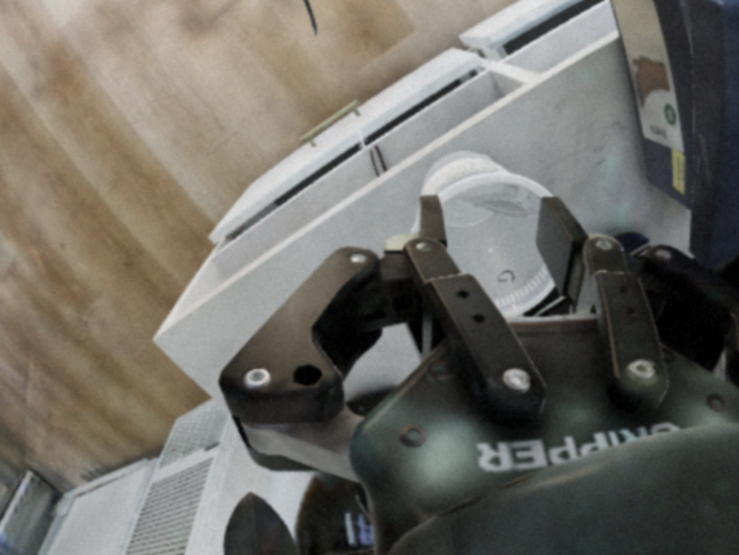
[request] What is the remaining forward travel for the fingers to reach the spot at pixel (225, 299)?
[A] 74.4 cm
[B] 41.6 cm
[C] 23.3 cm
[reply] [C]
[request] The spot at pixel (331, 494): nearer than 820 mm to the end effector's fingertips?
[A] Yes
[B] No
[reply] [A]
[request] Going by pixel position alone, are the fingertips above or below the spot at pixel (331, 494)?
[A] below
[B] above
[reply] [B]
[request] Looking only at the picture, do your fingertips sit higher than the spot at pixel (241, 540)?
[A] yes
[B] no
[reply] [A]
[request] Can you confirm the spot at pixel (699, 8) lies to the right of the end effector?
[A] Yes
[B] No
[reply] [A]
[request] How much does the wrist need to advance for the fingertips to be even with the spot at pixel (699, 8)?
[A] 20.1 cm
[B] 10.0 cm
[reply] [B]
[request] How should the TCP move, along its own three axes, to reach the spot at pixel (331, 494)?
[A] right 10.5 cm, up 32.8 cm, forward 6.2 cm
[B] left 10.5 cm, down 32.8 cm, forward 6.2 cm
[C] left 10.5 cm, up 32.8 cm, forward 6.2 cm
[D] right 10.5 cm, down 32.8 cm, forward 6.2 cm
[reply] [B]
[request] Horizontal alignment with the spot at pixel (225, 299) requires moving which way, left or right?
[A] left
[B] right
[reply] [A]
